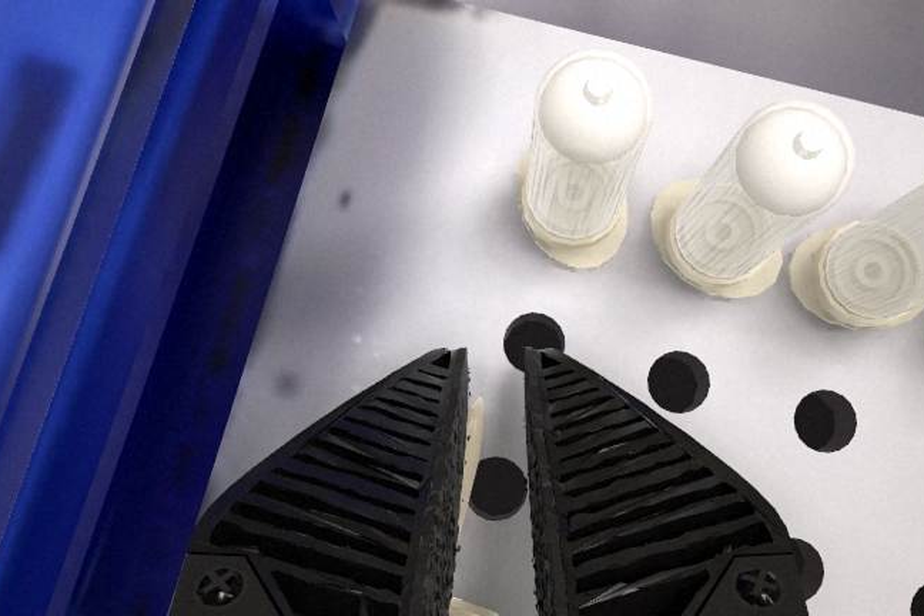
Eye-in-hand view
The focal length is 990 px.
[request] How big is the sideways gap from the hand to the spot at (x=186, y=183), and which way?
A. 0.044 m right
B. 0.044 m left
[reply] B
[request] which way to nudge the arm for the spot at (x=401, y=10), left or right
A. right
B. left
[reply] B
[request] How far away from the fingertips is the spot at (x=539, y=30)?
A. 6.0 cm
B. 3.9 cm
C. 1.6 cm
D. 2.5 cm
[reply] A
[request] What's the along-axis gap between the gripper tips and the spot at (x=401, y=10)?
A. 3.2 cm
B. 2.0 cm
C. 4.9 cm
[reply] C
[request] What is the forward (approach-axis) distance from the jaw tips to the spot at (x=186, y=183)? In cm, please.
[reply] 0.6 cm
